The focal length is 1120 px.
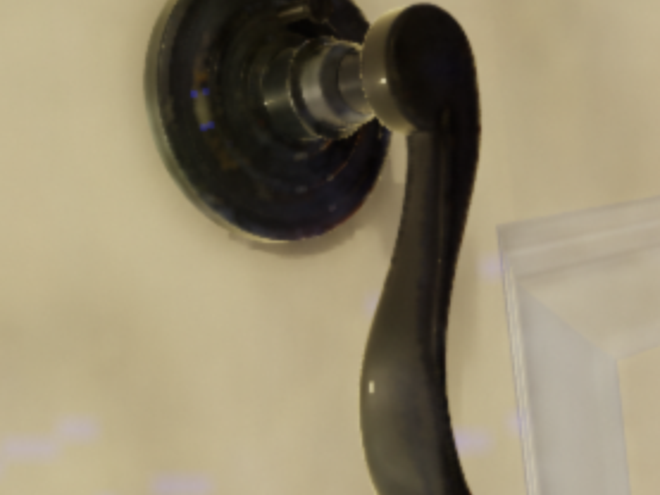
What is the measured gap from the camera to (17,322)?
22.3 centimetres

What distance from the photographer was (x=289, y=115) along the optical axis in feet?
0.80

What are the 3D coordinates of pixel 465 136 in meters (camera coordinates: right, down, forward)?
(0.027, -0.022, 0.224)

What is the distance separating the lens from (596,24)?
0.34 m

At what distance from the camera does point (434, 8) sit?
0.726ft

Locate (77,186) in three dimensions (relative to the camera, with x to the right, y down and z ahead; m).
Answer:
(-0.049, -0.012, 0.231)

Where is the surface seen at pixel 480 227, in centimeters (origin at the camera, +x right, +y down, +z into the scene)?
(4.1, -0.6, 30.5)

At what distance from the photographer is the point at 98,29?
23.5 centimetres

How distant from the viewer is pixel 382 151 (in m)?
0.27

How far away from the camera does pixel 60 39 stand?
0.755ft

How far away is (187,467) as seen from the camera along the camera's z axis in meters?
0.24

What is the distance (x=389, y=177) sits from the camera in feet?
0.93
